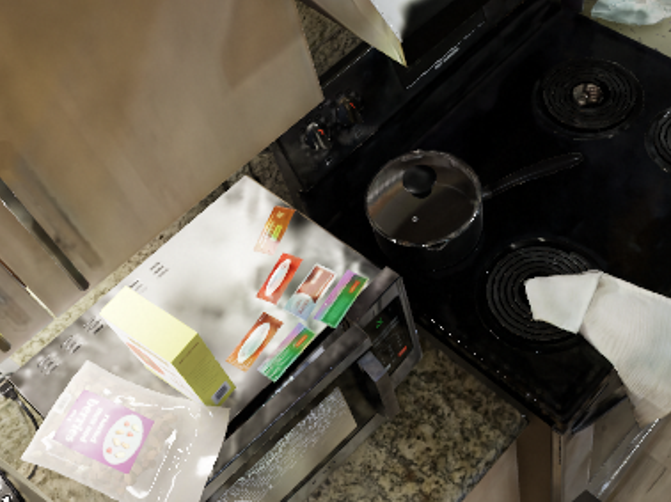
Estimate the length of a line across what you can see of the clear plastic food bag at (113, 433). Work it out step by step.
Physical size ≈ 22.9 cm
Opposite edges: (50, 412), (212, 467)
Size in the image = √((212 - 50)² + (467 - 412)²) = 171 px
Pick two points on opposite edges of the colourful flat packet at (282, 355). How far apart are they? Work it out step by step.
Physical size ≈ 8.7 cm
Opposite edges: (265, 375), (308, 328)
Size in the image = √((308 - 265)² + (375 - 328)²) = 64 px
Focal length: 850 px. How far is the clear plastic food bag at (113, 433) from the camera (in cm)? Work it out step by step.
Distance = focal length × physical size / size in the image = 850 × 22.9 / 171 = 113.8 cm
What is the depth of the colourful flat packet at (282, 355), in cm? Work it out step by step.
Distance = focal length × physical size / size in the image = 850 × 8.7 / 64 = 115.5 cm
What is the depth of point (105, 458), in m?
1.066
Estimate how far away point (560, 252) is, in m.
1.480
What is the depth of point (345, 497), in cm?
134.3
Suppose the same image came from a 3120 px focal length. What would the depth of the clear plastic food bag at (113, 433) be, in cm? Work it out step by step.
Distance = focal length × physical size / size in the image = 3120 × 22.9 / 171 = 417.8 cm
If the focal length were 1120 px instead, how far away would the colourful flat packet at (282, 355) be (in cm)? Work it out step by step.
Distance = focal length × physical size / size in the image = 1120 × 8.7 / 64 = 152.2 cm
